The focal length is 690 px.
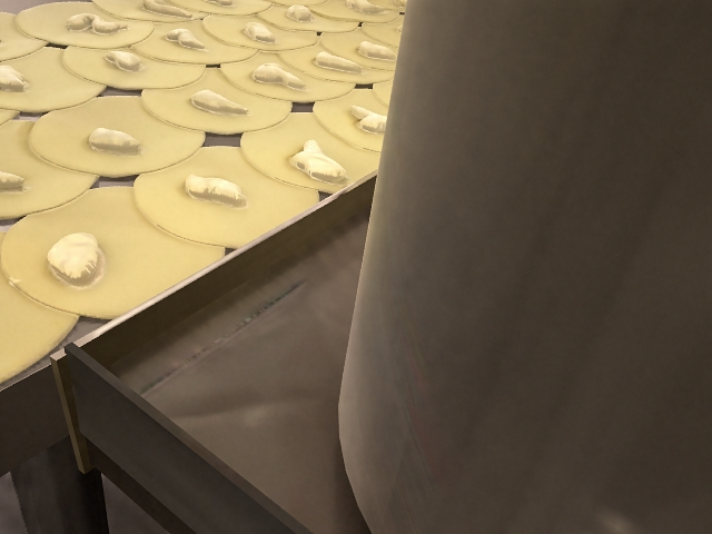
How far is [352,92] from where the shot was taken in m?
0.44

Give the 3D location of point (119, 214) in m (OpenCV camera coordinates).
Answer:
(-0.104, -0.023, 0.304)

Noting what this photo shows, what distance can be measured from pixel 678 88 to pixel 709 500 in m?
0.06

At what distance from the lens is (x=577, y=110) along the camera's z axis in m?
0.10

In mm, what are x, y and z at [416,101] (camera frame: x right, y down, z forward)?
(12, -32, 133)

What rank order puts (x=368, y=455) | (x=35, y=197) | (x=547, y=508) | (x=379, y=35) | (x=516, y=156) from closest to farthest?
(x=516, y=156), (x=547, y=508), (x=368, y=455), (x=35, y=197), (x=379, y=35)

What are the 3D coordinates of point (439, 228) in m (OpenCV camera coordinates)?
(0.016, -0.007, 0.129)

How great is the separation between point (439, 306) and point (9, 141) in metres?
0.28

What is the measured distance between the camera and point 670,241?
0.09 metres

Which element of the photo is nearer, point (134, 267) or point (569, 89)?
point (569, 89)

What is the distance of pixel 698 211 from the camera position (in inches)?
3.48

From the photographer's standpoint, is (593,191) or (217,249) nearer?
(593,191)

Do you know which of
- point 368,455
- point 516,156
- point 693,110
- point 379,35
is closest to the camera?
point 693,110

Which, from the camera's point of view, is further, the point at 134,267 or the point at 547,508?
the point at 134,267

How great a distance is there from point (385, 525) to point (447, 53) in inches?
4.67

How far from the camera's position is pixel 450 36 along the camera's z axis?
117 millimetres

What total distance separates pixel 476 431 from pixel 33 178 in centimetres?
26.0

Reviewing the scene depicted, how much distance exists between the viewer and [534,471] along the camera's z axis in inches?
4.97

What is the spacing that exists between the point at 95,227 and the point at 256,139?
0.368 feet

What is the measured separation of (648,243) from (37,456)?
11.31 inches

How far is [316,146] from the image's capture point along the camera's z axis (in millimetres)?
365

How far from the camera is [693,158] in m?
0.09

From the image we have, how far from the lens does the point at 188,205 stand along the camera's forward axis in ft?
1.03
